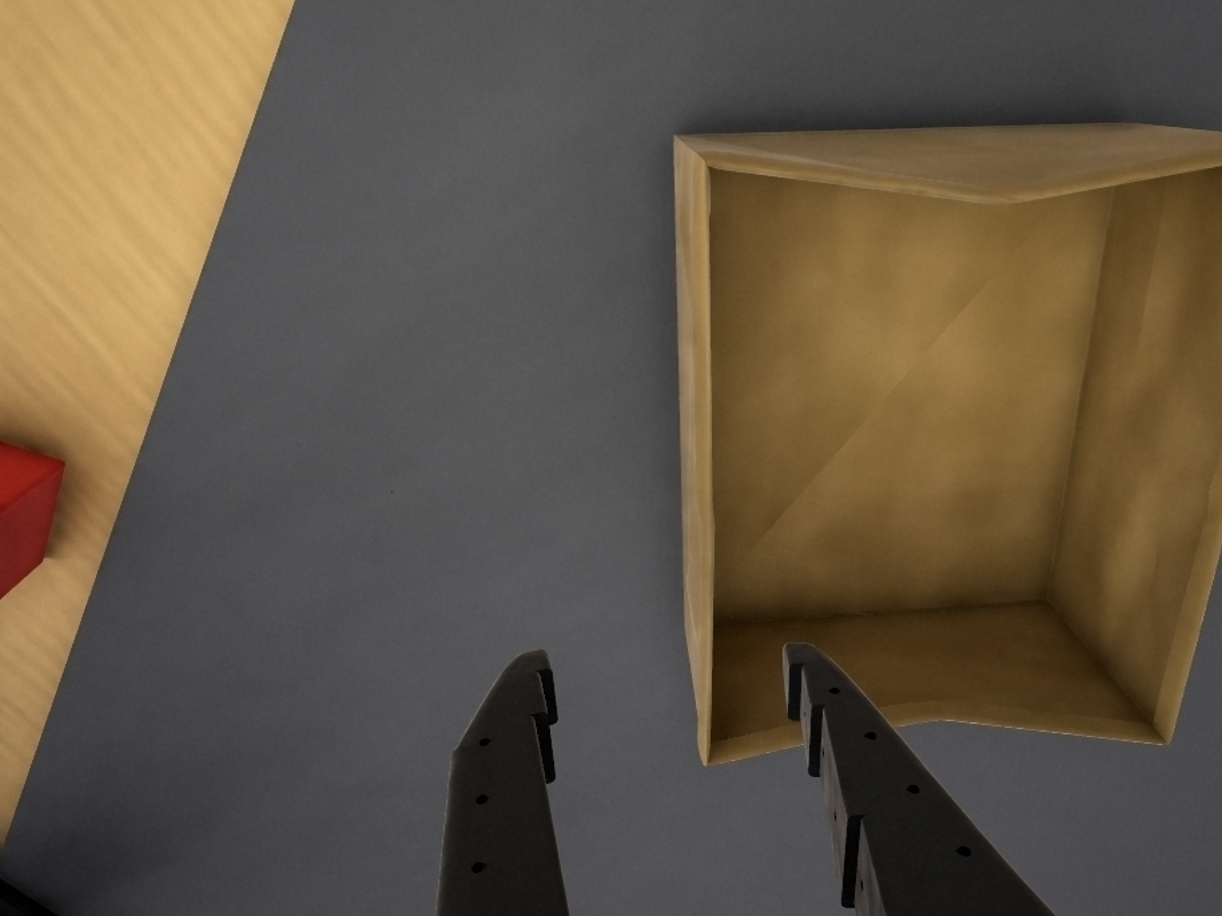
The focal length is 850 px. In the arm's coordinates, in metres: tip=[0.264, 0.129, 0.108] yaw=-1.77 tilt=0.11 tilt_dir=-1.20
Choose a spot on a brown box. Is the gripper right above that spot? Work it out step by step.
Brown box: pixel (914, 377)
Going straight down, the gripper lands at: (668, 466)
Offset right in the picture ~ 0.059 m
Offset up in the picture ~ 0.022 m
Picture right, in the arm's axes = (cos(yaw), sin(yaw)) = (cos(-1.77), sin(-1.77)) = (-0.198, -0.980)
Picture up, in the arm's axes = (-sin(yaw), cos(yaw)) = (0.980, -0.198)
Move = offset right * picture right + offset up * picture up = 0.059 * (-0.198, -0.980) + 0.022 * (0.980, -0.198) = (0.010, -0.062) m
Target = tip + move = (0.264, 0.129) + (0.010, -0.062) = (0.274, 0.067) m
Length of the move = sqrt(0.010**2 + (-0.062)**2) = 0.063 m
Lined up (within 0.02 m)? 0.063 >= 0.02, so no
